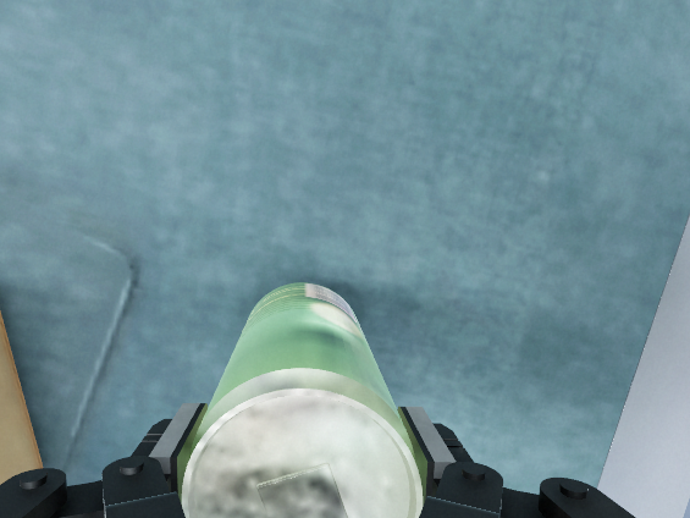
**If you measured from the camera, would the point at <228, 408> or the point at <260, 0> be closer?**
The point at <228, 408>

**From where this photo was taken, how far away is the point at <255, 164> (cm)?**
Approximately 26.1 centimeters

**Give me the depth of the point at <533, 470>. In cm, please.**
Approximately 28.7 centimeters

**Give me the depth of the point at <17, 9>. In cm, please.**
Approximately 24.6 centimeters

**Find the depth of the point at <594, 49>. In cm, please.**
Approximately 27.1 centimeters

**I want to know how far the point at <531, 262> is from the camera. In cm, please.**
Approximately 27.7 centimeters

**Any idea how far the point at <533, 470> is from the point at <17, 9> (cm)?**
Approximately 36.4 centimeters

